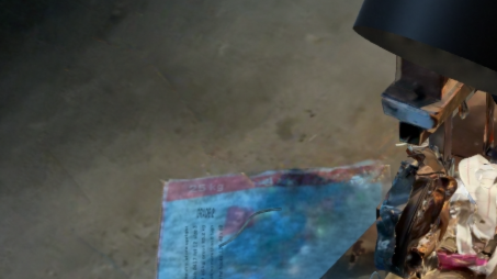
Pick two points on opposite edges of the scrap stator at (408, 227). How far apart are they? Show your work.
Actual size ≈ 13.4 cm
Endpoints: (388, 272), (439, 161)
Size in pixels = √((439 - 388)² + (272 - 161)²) = 122 px
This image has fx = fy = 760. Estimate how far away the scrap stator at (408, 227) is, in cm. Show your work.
Depth = focal length · actual size / size in pixels = 760 · 13.4 / 122 = 83.5 cm
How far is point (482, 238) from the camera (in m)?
0.99
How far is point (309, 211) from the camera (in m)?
2.14
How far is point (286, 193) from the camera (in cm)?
219.9
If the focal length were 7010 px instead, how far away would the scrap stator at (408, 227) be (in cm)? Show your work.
Depth = focal length · actual size / size in pixels = 7010 · 13.4 / 122 = 770.0 cm
